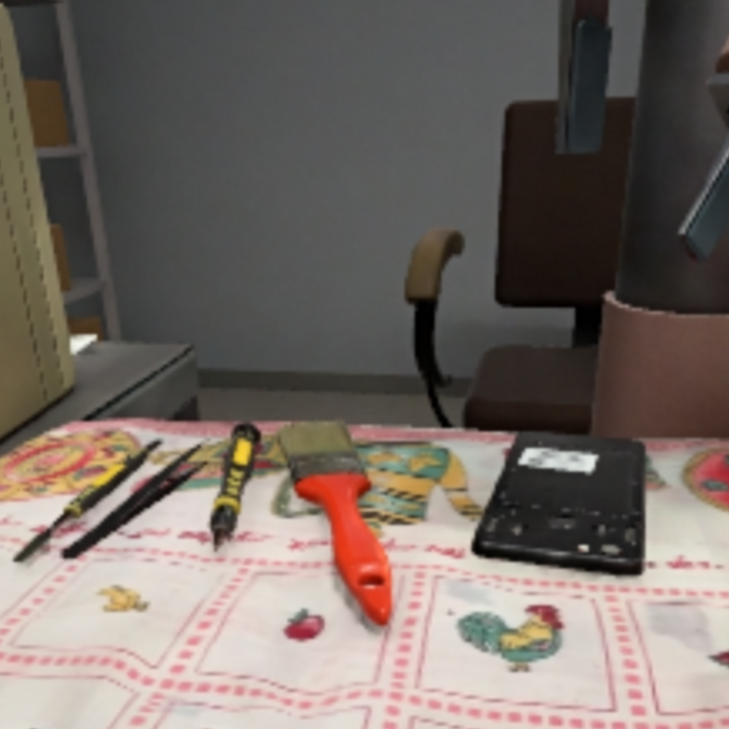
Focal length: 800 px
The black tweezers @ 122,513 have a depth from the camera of 38 centimeters.
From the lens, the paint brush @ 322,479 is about 40 centimeters away.
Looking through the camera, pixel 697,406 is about 78 centimeters away.
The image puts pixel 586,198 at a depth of 179 centimeters.
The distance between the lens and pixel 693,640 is 28 centimeters.
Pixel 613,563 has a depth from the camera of 32 centimeters.
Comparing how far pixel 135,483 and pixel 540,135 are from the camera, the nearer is pixel 135,483.
